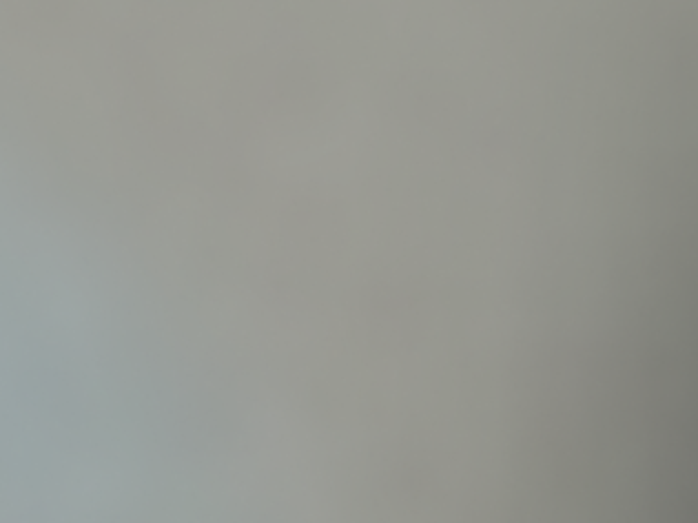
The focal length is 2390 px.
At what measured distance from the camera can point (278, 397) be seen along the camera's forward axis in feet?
0.300

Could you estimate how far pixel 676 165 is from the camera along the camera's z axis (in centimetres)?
9.1

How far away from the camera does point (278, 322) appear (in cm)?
9.1

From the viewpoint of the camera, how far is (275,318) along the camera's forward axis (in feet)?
0.299

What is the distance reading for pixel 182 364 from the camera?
3.58 inches

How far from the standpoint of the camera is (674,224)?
9.1 centimetres

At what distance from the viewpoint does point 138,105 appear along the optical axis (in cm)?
9.0

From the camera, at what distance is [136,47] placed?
90mm

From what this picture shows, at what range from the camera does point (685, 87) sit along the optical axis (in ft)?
0.298
